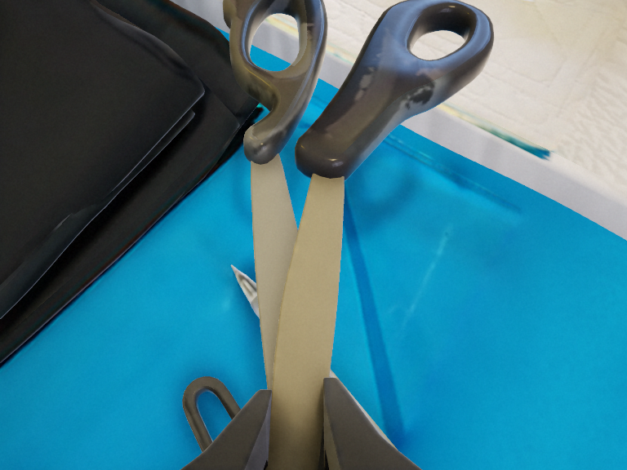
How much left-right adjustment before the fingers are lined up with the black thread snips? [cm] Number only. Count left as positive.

+3.9

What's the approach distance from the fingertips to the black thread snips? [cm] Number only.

8.8

